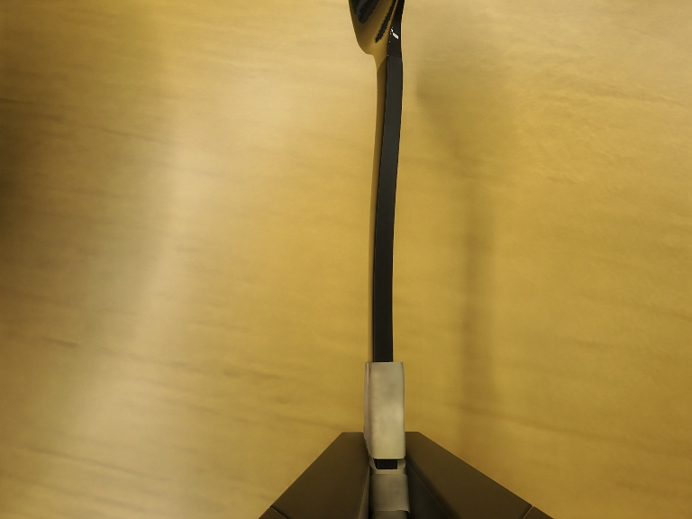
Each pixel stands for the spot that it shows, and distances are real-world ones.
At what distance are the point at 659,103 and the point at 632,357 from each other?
0.237 feet

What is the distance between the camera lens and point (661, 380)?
15.1 cm

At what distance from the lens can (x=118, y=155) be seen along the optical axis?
0.577 feet

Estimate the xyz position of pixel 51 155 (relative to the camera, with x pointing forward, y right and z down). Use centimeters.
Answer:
(17.7, -8.4, -3.0)

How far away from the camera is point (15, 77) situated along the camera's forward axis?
0.608ft

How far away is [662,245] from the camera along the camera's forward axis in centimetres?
16.0

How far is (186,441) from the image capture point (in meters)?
0.15

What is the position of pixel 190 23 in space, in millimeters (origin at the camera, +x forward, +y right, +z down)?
(187, -47, -72)

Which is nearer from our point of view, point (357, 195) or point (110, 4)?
point (357, 195)

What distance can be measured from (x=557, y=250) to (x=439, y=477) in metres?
0.10

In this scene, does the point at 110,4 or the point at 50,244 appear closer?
the point at 50,244

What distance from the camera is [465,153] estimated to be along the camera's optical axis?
0.560 feet

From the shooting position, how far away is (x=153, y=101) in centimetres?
18.0

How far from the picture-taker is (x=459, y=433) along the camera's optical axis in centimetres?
15.0

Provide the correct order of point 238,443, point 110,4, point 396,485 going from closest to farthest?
point 396,485, point 238,443, point 110,4

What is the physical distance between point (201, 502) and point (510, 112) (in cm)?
13.1

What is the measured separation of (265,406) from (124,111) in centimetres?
9.5

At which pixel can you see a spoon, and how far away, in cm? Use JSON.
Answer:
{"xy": [386, 398], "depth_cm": 9.3}
